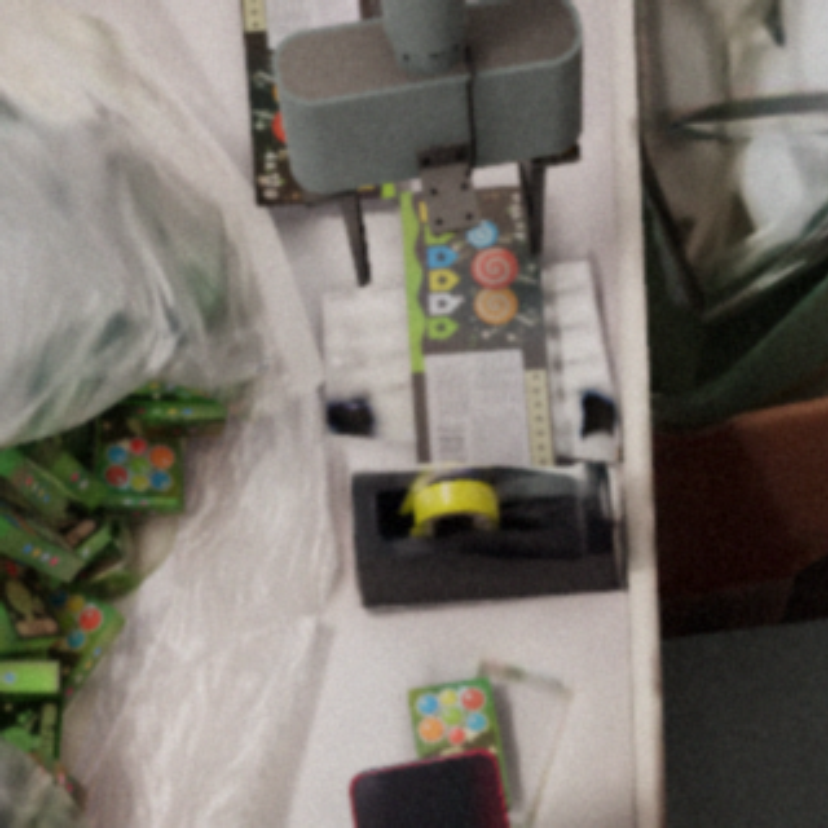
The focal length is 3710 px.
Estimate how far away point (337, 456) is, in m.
2.15
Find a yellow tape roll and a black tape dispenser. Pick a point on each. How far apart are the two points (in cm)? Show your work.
Yellow tape roll: at (454, 498), depth ~ 205.5 cm
Black tape dispenser: at (557, 529), depth ~ 210.0 cm
Difference in the image plane ~ 5.9 cm
Depth difference = 210.0 - 205.5 = 4.5 cm
Straight-line distance = sqrt(difference in the image plane**2 + depth difference**2) = sqrt(5.9**2 + 4.5**2) = 7.4 cm
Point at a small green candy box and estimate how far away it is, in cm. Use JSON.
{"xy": [47, 547], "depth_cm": 202.2}
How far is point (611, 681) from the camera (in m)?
2.10
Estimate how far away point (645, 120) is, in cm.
237.8
